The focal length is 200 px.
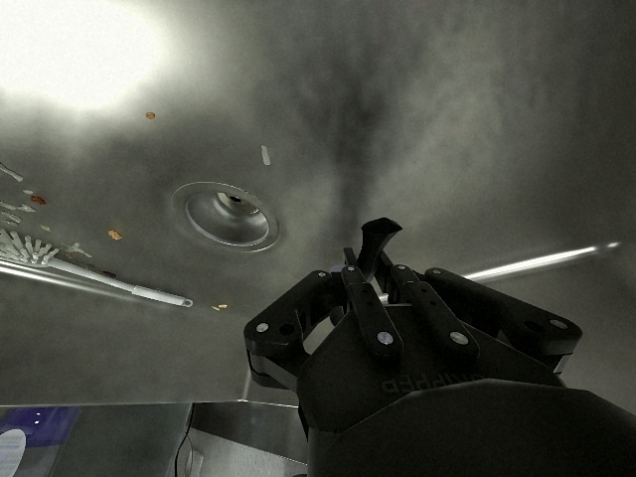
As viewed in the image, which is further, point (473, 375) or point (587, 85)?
point (587, 85)

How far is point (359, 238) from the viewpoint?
22.9 cm

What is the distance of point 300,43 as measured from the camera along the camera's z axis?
0.098 m

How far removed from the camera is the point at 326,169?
157mm

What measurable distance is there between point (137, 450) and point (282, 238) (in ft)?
2.304

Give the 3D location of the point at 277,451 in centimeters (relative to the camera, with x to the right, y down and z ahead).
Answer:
(-9.6, 51.1, 47.3)

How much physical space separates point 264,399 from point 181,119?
0.490 metres

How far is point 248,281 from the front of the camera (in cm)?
33.0

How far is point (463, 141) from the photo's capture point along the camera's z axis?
13.4 cm

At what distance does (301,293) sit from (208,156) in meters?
0.130

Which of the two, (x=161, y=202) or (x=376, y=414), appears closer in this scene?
(x=376, y=414)

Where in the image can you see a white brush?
(31, 257)

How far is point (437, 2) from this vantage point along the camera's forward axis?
0.086 m

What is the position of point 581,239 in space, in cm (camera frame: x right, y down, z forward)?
(28.3, 0.2, 21.1)

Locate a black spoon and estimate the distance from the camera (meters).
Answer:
[367, 264], 0.142 meters

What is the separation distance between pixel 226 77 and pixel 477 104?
0.146 m

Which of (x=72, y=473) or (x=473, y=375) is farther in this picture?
(x=72, y=473)

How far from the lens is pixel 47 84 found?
11.4 centimetres

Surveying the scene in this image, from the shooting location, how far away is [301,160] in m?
0.151
